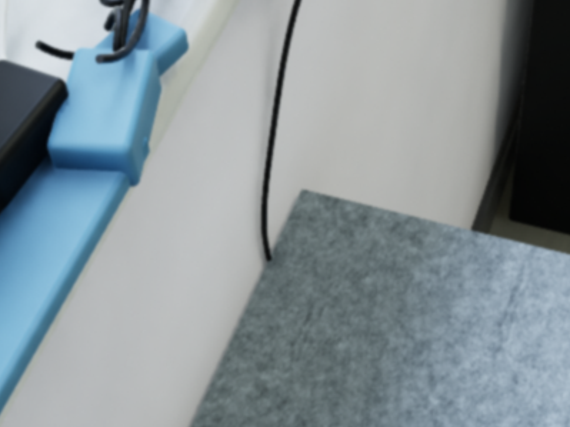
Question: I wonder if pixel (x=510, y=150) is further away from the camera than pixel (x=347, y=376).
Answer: Yes.

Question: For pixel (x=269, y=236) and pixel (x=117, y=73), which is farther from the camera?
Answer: pixel (x=269, y=236)

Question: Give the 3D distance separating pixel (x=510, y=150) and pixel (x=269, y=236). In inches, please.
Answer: 39.4

